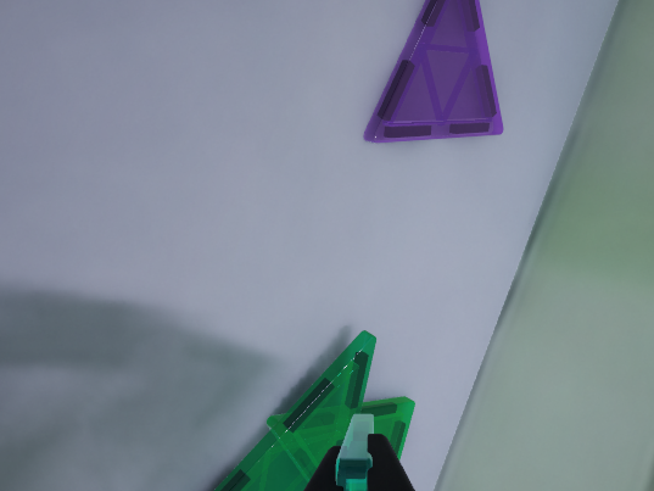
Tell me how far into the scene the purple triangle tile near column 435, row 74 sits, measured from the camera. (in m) 0.202 m.
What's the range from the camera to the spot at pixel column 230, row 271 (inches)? Roughly 6.9 in from the viewpoint.
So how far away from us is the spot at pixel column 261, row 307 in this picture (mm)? Its depth is about 186 mm.
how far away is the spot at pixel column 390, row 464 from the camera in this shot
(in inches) Looks like 3.7 in.
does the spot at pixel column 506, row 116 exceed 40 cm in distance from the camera no
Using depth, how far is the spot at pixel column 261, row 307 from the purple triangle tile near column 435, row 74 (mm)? 94 mm
